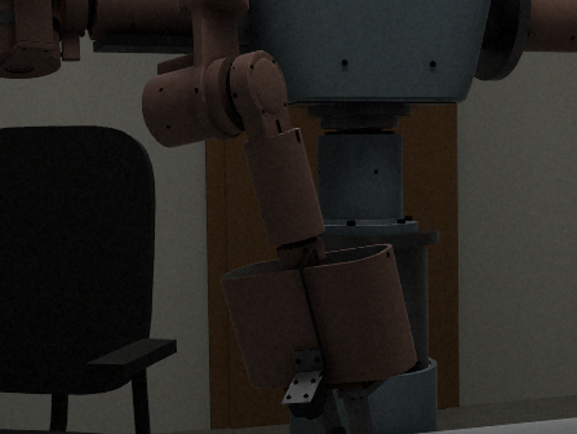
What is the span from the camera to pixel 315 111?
50.18 inches

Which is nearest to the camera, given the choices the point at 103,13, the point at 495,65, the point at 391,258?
the point at 391,258

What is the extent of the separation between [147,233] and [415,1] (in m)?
1.192

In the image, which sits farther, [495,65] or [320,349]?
[495,65]

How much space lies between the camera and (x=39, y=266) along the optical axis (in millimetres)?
2352

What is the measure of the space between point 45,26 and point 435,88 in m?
0.424

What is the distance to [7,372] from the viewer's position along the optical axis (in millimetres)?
2346

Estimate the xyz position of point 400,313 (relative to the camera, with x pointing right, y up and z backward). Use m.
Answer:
(0.086, -0.074, -0.853)

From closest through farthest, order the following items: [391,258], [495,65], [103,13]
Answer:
[391,258]
[103,13]
[495,65]

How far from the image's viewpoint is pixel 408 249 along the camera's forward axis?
4.122 ft

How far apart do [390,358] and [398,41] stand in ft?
1.575

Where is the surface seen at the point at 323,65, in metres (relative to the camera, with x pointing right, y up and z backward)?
(0.037, 0.163, -1.197)

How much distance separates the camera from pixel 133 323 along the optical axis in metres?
2.289

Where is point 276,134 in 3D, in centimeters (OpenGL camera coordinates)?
(-0.9, 6.3, -85.9)

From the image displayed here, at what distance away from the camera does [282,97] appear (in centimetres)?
87.5

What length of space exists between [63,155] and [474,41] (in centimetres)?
130.0

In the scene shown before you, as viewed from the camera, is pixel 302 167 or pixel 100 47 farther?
pixel 100 47

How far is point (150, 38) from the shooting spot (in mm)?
1188

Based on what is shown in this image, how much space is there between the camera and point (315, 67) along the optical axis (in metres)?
1.196

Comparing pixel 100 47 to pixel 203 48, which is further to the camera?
pixel 100 47

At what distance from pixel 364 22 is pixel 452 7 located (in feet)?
0.355

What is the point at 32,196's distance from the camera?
2.372 m

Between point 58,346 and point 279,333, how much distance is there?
1.522 meters
